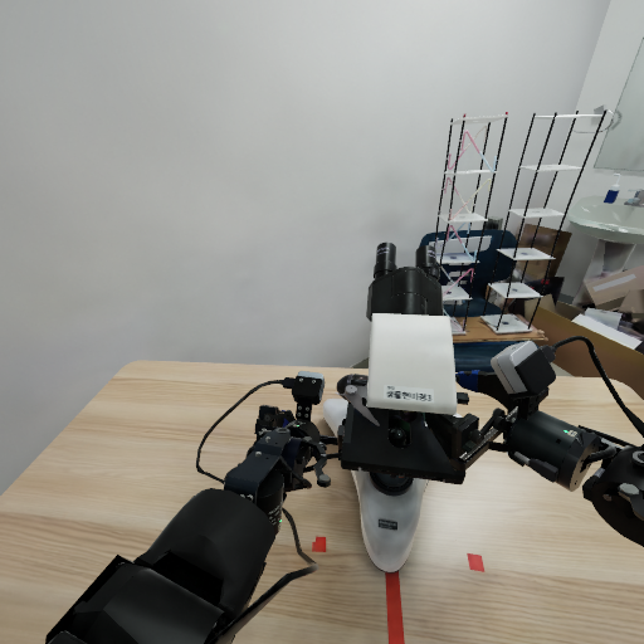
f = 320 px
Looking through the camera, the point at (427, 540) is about 47 cm away.
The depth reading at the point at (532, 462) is 30 cm.
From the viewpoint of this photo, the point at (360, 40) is 104 cm away.
